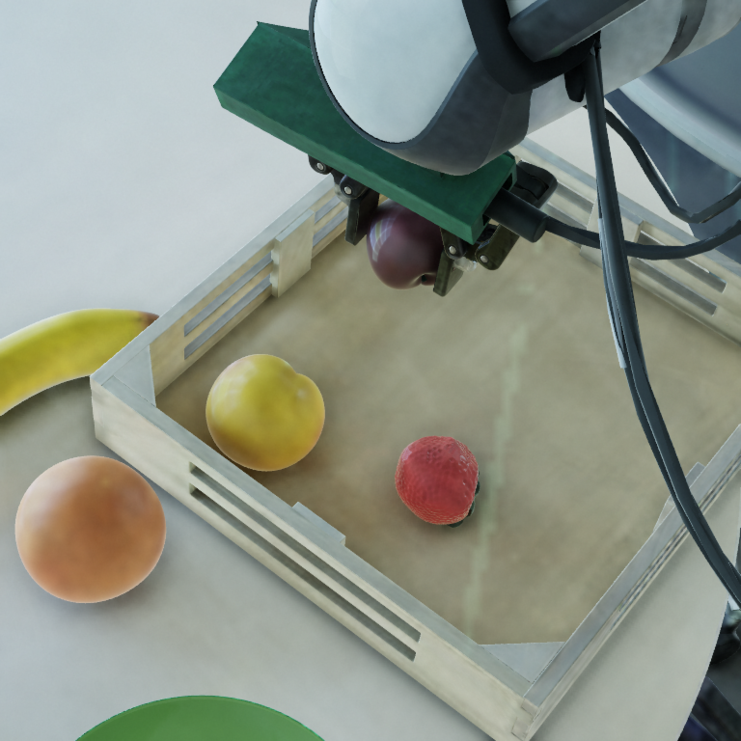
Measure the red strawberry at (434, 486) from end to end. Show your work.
Actual span: about 4.6 cm
Endpoints: (425, 521), (449, 437)
Apparent span = sqrt((449 - 425)^2 + (521 - 437)^2) = 87 px
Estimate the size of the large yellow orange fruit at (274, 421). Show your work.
Actual span: about 6.1 cm
Endpoints: (216, 379), (311, 448)
Apparent span = sqrt((311 - 216)^2 + (448 - 379)^2) = 117 px
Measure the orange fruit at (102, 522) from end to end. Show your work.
Actual span: about 7.1 cm
Endpoints: (23, 562), (157, 495)
Apparent span = sqrt((157 - 23)^2 + (562 - 495)^2) = 150 px
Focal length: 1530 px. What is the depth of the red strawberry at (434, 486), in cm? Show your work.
Depth = focal length * actual span / apparent span = 1530 * 4.6 / 87 = 80.9 cm
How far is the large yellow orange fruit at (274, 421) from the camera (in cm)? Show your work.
Depth = focal length * actual span / apparent span = 1530 * 6.1 / 117 = 79.8 cm
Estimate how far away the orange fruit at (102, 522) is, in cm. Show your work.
Depth = focal length * actual span / apparent span = 1530 * 7.1 / 150 = 72.4 cm
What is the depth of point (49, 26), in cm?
102.0
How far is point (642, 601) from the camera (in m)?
0.80
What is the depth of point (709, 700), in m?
0.82
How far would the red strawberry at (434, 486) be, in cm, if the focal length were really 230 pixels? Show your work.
Depth = focal length * actual span / apparent span = 230 * 4.6 / 87 = 12.2 cm
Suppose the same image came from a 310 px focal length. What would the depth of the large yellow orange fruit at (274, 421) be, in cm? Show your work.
Depth = focal length * actual span / apparent span = 310 * 6.1 / 117 = 16.2 cm
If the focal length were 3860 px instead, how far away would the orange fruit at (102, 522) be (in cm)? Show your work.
Depth = focal length * actual span / apparent span = 3860 * 7.1 / 150 = 182.7 cm
